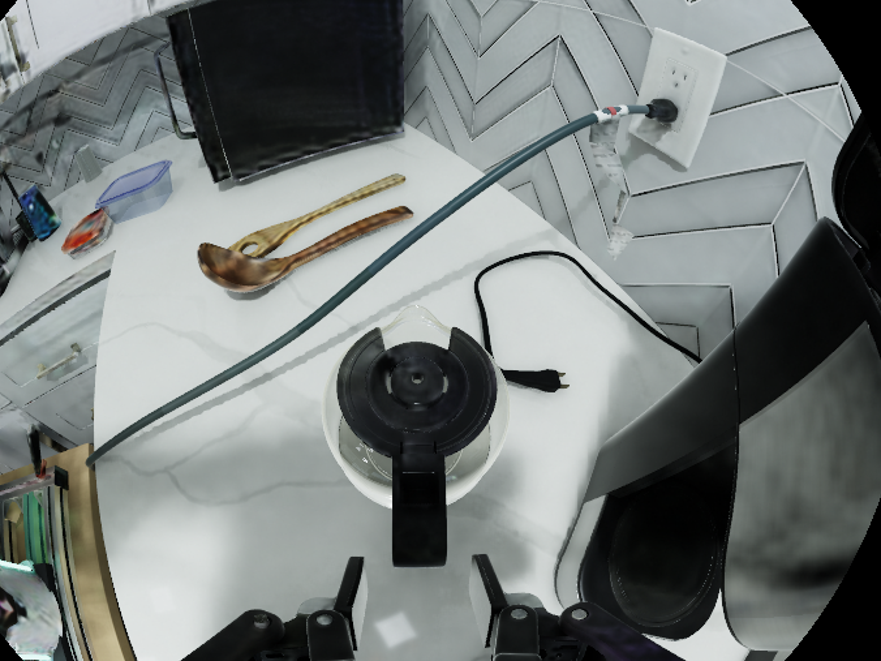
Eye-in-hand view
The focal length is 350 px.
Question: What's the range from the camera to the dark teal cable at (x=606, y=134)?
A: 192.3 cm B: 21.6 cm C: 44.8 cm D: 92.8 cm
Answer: B

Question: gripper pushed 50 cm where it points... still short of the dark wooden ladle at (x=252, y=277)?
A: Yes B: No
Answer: B

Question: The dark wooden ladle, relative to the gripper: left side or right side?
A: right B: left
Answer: B

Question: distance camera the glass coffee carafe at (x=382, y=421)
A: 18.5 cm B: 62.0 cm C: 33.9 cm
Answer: A

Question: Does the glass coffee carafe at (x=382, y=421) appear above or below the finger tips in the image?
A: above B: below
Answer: A

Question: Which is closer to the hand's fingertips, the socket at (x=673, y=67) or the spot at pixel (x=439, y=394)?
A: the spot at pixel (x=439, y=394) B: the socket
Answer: A

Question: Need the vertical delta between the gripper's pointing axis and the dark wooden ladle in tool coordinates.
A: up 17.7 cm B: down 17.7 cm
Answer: A

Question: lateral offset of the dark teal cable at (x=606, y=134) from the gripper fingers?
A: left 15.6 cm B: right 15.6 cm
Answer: B

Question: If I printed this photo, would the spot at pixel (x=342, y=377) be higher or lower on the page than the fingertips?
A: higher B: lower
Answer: A

